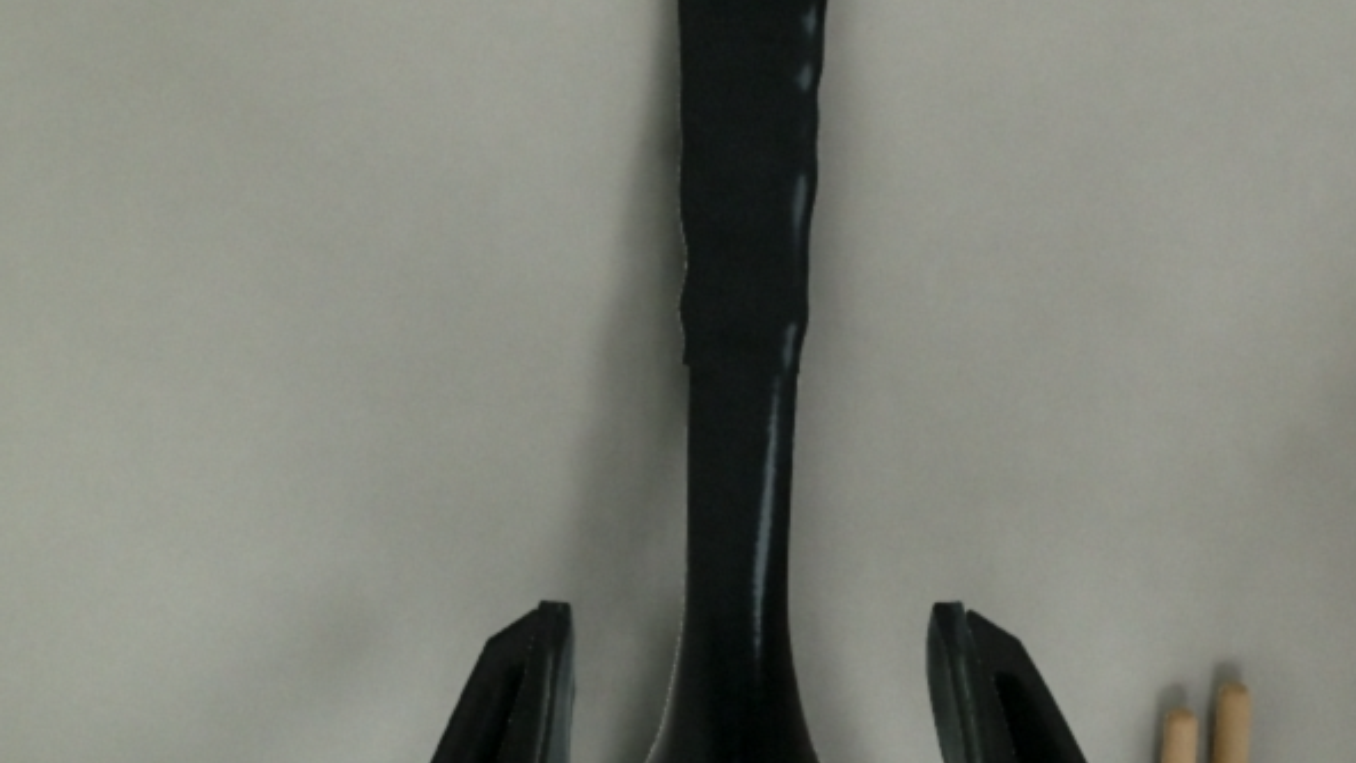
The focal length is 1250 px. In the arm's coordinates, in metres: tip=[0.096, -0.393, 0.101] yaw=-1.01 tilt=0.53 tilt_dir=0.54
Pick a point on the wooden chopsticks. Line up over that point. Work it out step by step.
Wooden chopsticks: pixel (1226, 745)
Going straight down, the gripper lands at: (752, 617)
Gap right in the image ≈ 0.061 m
Gap up in the image ≈ -0.024 m
Image right, in the arm's axes = (cos(yaw), sin(yaw)) = (cos(-1.01), sin(-1.01)) = (0.532, -0.847)
Image up, in the arm's axes = (-sin(yaw), cos(yaw)) = (0.847, 0.532)
Move = gap right × image right + gap up × image up = 0.061 × (0.532, -0.847) + (-0.024) × (0.847, 0.532) = (0.012, -0.064) m
Goal = tip + move = (0.096, -0.393) + (0.012, -0.064) = (0.108, -0.457) m
Length of the move = √(0.012² + (-0.064)²) = 0.065 m
Already lined up (within 0.02 m)? 0.065 ≥ 0.02, so no
